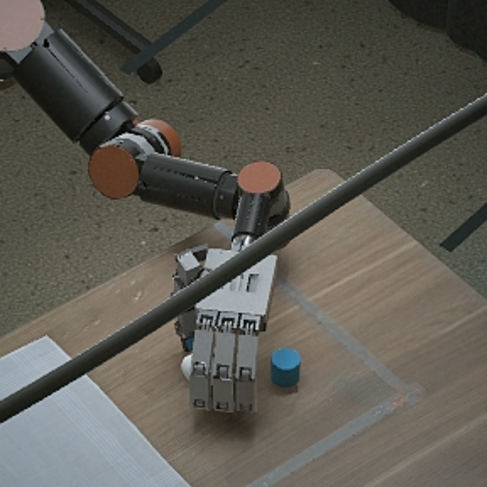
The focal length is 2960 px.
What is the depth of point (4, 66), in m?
4.60
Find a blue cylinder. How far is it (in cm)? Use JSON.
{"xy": [288, 361], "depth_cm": 428.5}
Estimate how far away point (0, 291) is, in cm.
575.2
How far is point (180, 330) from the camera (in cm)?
430.2
